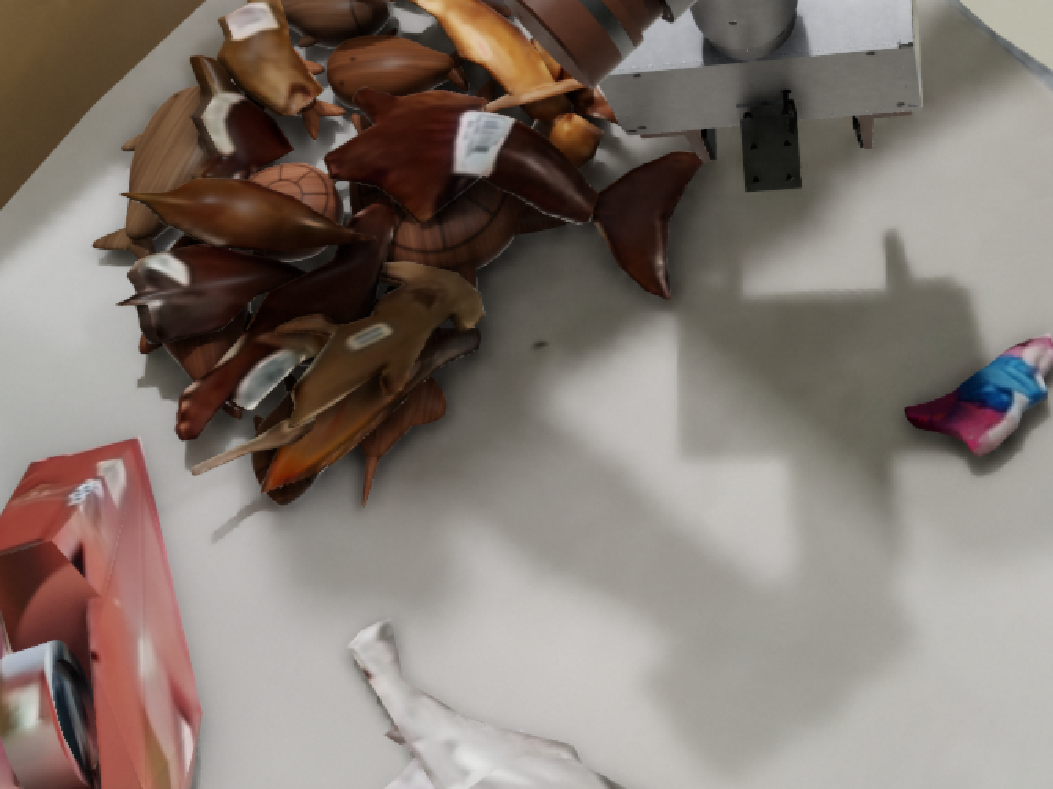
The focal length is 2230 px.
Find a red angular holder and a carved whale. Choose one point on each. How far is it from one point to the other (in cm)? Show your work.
Red angular holder: at (38, 565), depth ≈ 117.2 cm
Carved whale: at (429, 126), depth ≈ 122.6 cm
Offset across the image ≈ 31.6 cm
Depth offset = 122.6 - 117.2 = 5.4 cm
Straight-line distance = sqrt(offset across the image^2 + depth offset^2) = sqrt(31.6^2 + 5.4^2) = 32.1 cm
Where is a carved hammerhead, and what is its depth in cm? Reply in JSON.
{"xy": [421, 299], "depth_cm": 122.3}
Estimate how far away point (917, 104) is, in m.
1.058
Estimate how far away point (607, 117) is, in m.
1.242
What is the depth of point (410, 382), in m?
1.215
